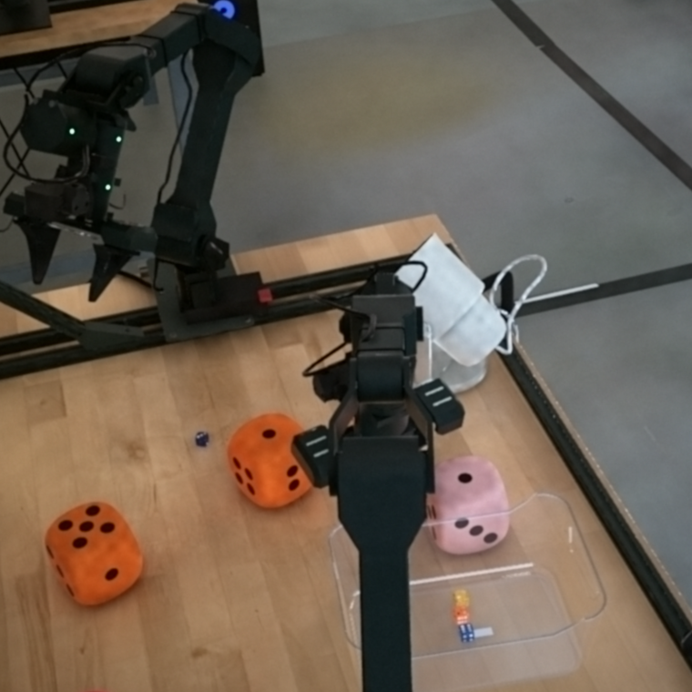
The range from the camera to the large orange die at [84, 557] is 4.3 feet.
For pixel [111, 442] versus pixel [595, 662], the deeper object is pixel [111, 442].
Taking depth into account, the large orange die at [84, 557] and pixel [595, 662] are 1.8 feet apart.
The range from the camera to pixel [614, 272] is 10.1 feet.
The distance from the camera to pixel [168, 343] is 5.6 feet.
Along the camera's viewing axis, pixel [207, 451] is 5.0 feet out.
